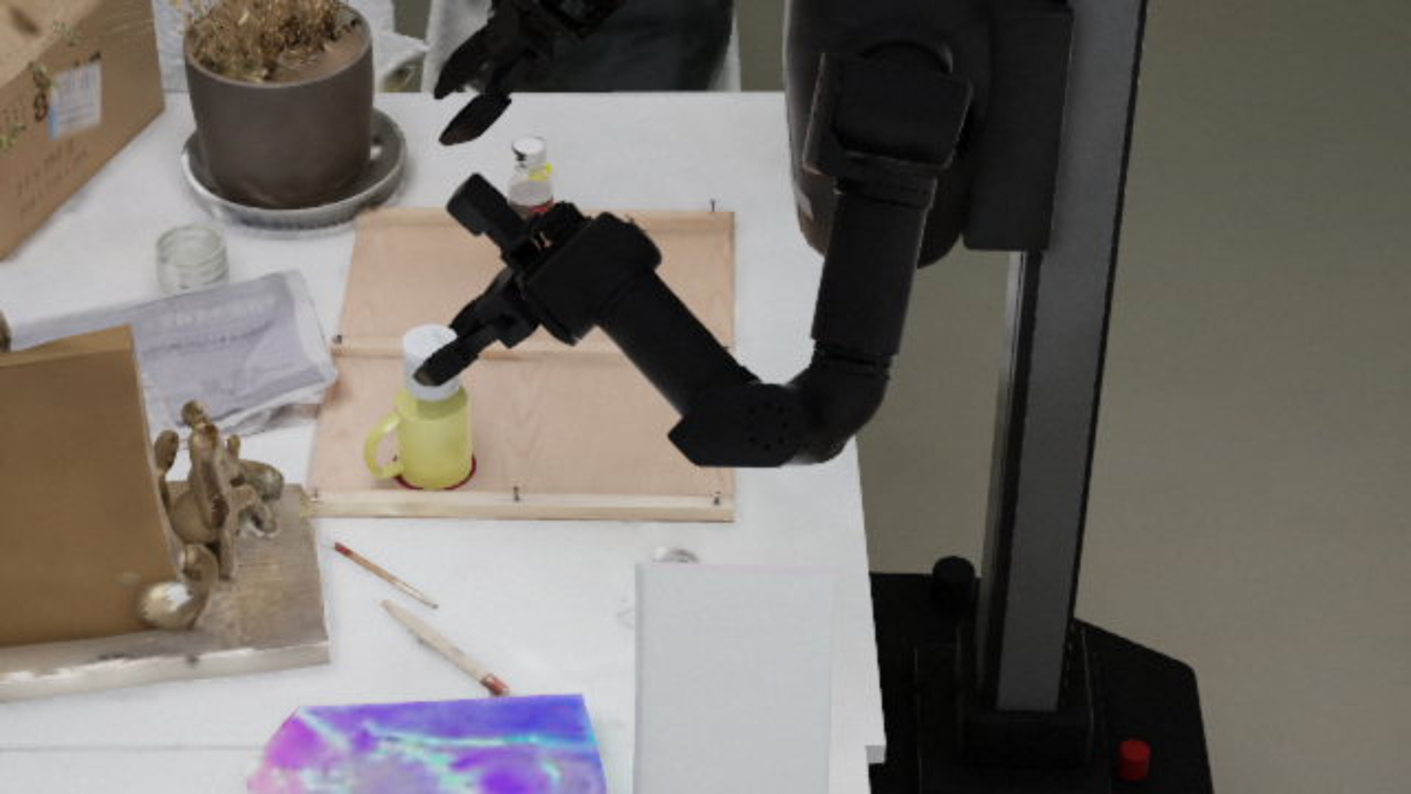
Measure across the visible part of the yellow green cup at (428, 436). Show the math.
Real size ≈ 10.7 cm
Edge pixels: (368, 434), (469, 438)
Size in pixels = √((469 − 368)² + (438 − 434)²) = 101 px
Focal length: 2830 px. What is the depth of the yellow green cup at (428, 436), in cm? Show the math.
Depth = focal length × real size / size in pixels = 2830 × 10.7 / 101 = 299.8 cm
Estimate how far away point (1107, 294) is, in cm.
290.4
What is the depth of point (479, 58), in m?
3.176
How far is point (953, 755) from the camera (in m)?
3.310
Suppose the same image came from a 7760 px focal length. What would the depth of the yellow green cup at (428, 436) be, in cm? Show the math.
Depth = focal length × real size / size in pixels = 7760 × 10.7 / 101 = 822.1 cm
